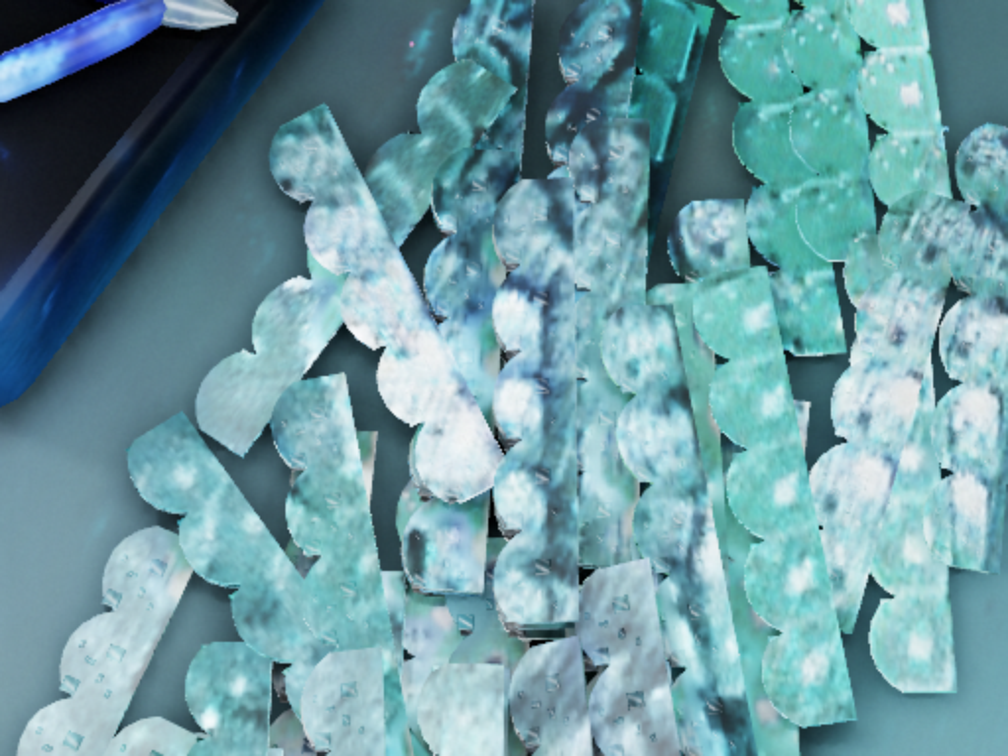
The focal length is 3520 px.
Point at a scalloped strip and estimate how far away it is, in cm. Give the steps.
Pixel: (662, 536)
Edge pixels: (633, 541), (714, 526)
Size in pixels = sqrt((714 - 633)**2 + (541 - 526)**2) = 82 px
True size ~ 2.3 cm
Distance from the camera = focal length * true size / size in pixels = 3520 * 2.3 / 82 = 98.7 cm
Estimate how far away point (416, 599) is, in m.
0.955
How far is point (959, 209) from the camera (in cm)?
99.0
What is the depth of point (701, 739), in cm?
91.6
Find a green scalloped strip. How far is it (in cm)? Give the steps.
Pixel: (825, 203)
Edge pixels: (789, 133), (867, 127)
Size in pixels = sqrt((867 - 789)**2 + (133 - 127)**2) = 78 px
True size ~ 2.3 cm
Distance from the camera = focal length * true size / size in pixels = 3520 * 2.3 / 78 = 103.8 cm
